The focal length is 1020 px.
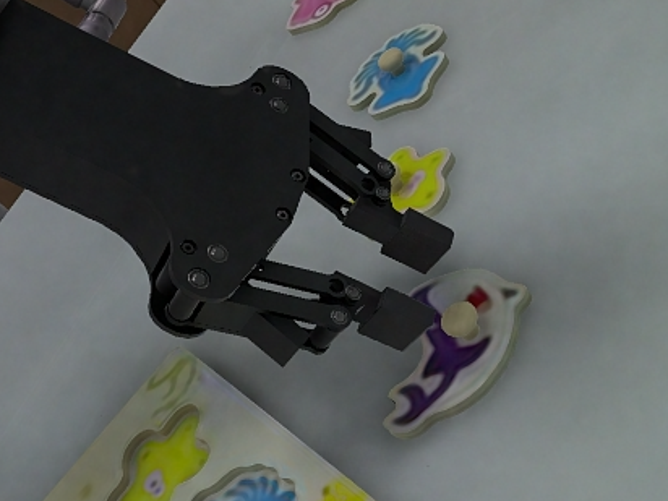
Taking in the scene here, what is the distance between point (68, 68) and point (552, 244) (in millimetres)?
164

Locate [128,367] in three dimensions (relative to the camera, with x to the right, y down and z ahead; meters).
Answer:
(-0.092, 0.052, 0.457)

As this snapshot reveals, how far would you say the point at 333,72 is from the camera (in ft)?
1.716

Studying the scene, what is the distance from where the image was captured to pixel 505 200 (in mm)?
372

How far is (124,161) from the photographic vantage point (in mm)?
283

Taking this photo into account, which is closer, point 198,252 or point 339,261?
point 198,252

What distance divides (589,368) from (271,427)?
0.116 meters

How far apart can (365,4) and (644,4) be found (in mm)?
189

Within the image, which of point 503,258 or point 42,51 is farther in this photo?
point 503,258

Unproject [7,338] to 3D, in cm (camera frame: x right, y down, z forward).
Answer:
(-17.6, 4.7, 55.4)

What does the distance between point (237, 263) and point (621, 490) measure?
0.120 meters

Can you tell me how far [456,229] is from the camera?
1.241ft

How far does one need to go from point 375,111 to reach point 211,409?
16.0 centimetres

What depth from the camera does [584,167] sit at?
357 millimetres

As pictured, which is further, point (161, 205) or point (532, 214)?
point (532, 214)

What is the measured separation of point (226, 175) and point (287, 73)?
0.159 ft

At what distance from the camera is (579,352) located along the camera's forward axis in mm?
304

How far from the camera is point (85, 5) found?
0.321 m

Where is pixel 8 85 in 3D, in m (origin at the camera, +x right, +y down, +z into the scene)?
(-0.088, -0.045, 0.281)

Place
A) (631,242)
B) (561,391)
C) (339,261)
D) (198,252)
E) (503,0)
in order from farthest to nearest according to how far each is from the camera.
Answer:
(503,0) → (339,261) → (631,242) → (561,391) → (198,252)

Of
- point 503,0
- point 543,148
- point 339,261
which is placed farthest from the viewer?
point 503,0

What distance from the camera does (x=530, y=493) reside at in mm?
281

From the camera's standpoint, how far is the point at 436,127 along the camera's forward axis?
0.431m
